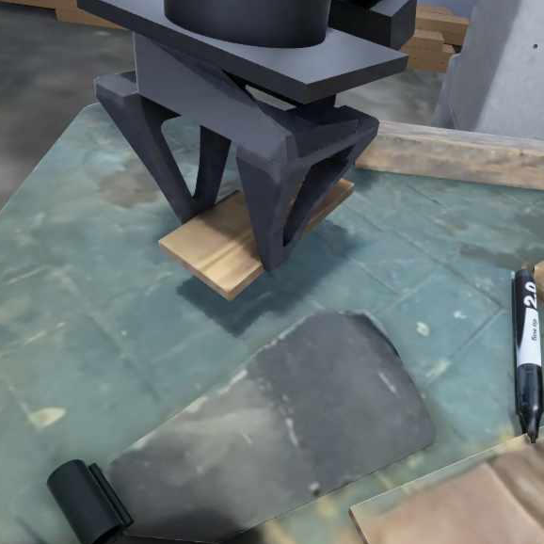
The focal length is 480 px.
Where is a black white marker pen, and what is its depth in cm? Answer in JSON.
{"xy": [528, 302], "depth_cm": 27.6}
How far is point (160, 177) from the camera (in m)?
0.205
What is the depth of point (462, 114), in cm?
54.3
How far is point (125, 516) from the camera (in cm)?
17.6
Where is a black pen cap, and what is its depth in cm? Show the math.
Location: (87, 498)
Opposite edges: (62, 464), (113, 542)
Size in the image = sqrt((113 - 62)^2 + (542 - 464)^2) = 93 px
Actual size: about 3.4 cm
Distance = focal length * actual size / size in the image = 480 * 3.4 / 93 = 17.5 cm
